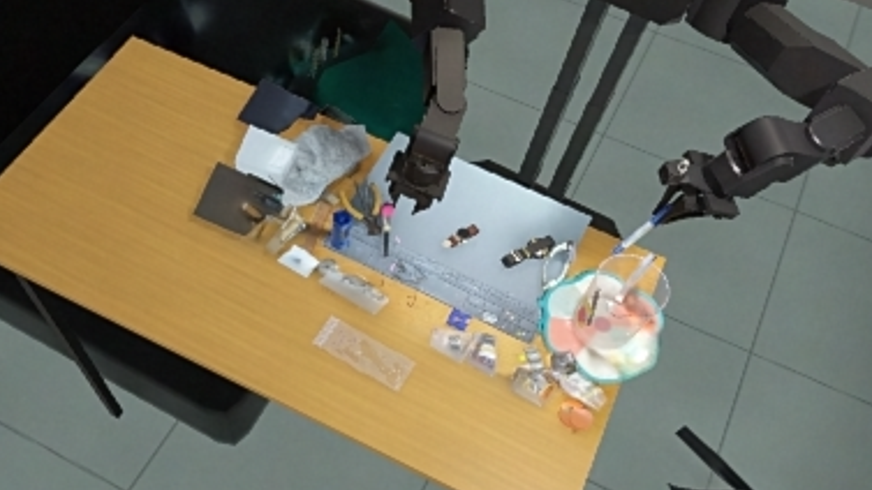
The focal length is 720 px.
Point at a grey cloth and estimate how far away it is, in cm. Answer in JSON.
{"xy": [322, 162], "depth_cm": 145.6}
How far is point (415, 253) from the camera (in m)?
1.379
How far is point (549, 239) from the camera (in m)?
1.379
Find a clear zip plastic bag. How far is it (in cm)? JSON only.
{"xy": [331, 333], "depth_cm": 129.0}
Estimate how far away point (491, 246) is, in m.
1.394
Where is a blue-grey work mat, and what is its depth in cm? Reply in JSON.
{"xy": [491, 199], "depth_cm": 144.5}
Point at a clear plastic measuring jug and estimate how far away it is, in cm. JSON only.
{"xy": [625, 273], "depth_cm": 126.6}
